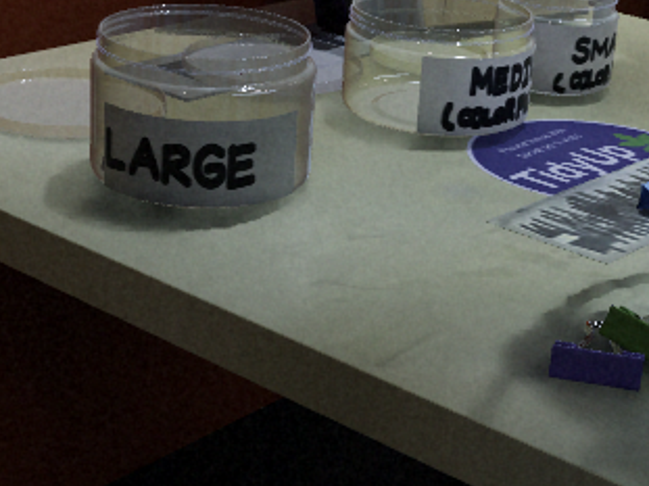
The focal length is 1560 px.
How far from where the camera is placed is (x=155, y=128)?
66.4 centimetres

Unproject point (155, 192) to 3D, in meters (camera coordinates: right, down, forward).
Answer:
(-0.073, -0.022, 0.675)

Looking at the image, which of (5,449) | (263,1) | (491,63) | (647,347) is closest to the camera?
(647,347)

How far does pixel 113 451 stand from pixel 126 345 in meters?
0.077

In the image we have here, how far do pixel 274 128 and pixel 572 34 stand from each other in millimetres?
252

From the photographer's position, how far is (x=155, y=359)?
3.483 ft

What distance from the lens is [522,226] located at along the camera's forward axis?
684 mm

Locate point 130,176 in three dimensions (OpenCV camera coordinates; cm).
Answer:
(-8.4, -2.9, 67.8)

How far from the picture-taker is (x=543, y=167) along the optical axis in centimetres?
75.9

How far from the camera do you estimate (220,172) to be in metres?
0.670

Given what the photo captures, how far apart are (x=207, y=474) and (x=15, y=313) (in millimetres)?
252

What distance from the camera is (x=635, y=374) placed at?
541 mm

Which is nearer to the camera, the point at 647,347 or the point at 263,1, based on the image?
the point at 647,347

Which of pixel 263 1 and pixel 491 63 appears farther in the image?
pixel 263 1

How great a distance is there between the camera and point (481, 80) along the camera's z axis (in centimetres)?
78.1

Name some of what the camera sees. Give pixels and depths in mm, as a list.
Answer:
- clear lid (61, 109): 794 mm
- clear large jar (155, 134): 665 mm
- clear medium jar (478, 80): 781 mm
- purple binder clip (591, 372): 544 mm
- green clip (627, 326): 561 mm

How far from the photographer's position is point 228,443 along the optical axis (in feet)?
3.772

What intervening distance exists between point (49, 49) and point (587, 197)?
0.349m
